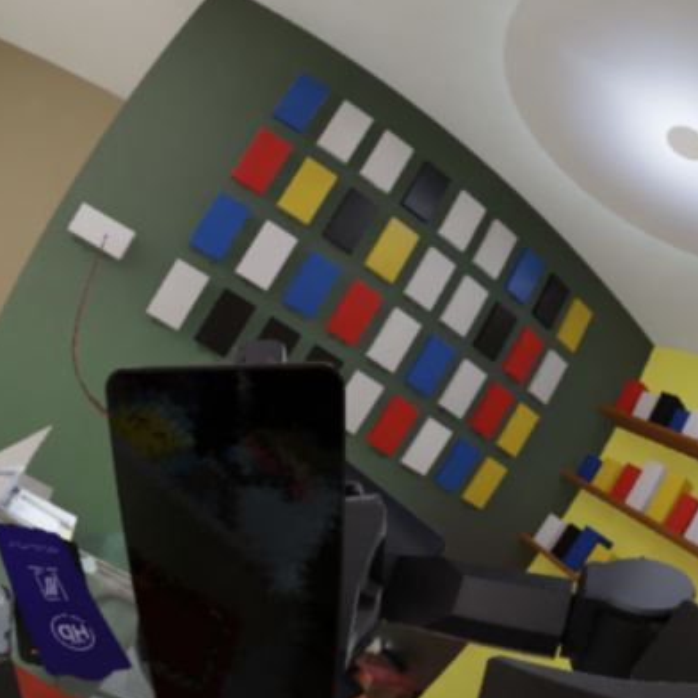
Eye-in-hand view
The surface at (367, 513) appears at a camera distance of 214mm.
The camera's distance to the surface at (565, 588) comes out to 437mm.
The z-distance from the camera to the purple screen guard card at (61, 640) is 256mm.
For the surface at (275, 357) versus the surface at (479, 622), closer to the camera is the surface at (275, 357).
Out of the surface at (257, 380) and the surface at (572, 675), the one further from the camera is the surface at (257, 380).
Measured from the camera, the surface at (282, 485) is 143mm away.
